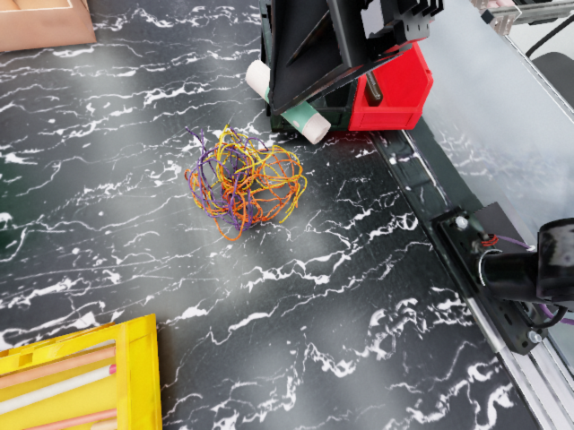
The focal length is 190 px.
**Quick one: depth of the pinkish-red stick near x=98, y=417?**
The pinkish-red stick near x=98, y=417 sits about 181 mm away.

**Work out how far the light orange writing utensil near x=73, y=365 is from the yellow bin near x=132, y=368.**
It comes to 78 mm.

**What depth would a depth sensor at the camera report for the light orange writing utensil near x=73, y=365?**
Approximately 187 mm.

